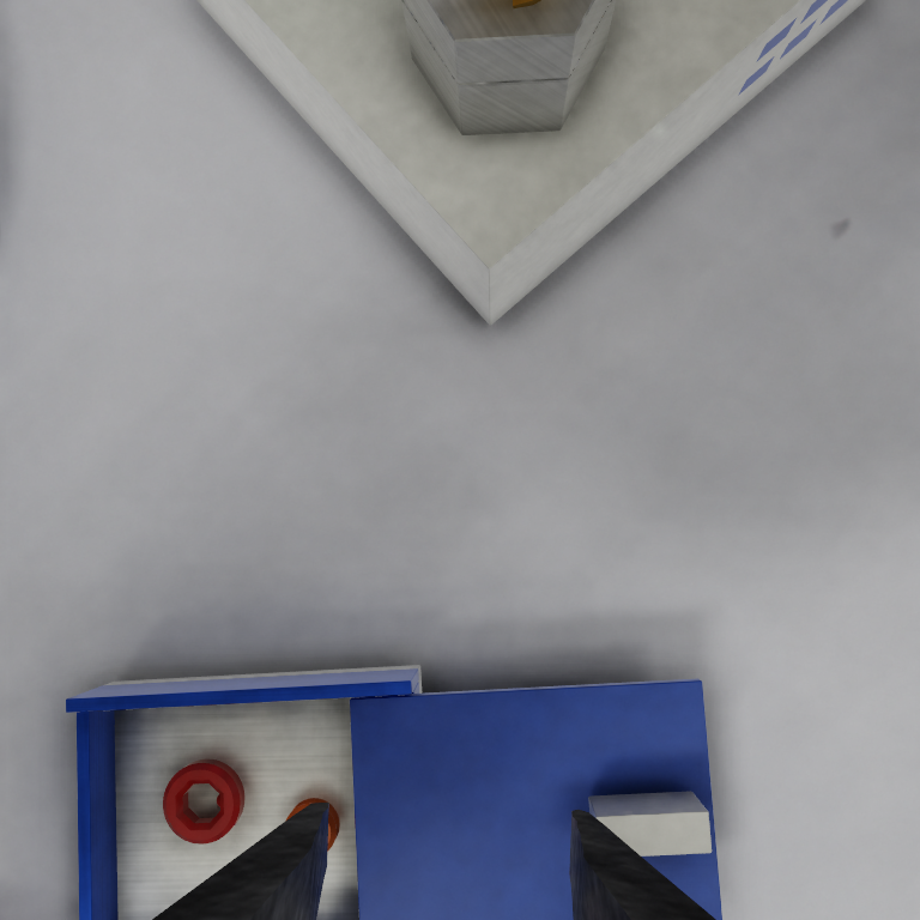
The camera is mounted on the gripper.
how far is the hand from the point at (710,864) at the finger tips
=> 3.2 in
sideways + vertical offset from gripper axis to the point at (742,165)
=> right by 2.9 in, up by 4.5 in
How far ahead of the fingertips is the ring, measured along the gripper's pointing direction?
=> 2.6 in
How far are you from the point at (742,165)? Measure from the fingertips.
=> 6.9 in
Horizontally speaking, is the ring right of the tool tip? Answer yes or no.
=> no
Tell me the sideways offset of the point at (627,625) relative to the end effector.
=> right by 1.6 in
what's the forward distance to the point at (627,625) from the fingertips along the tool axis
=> 3.3 in
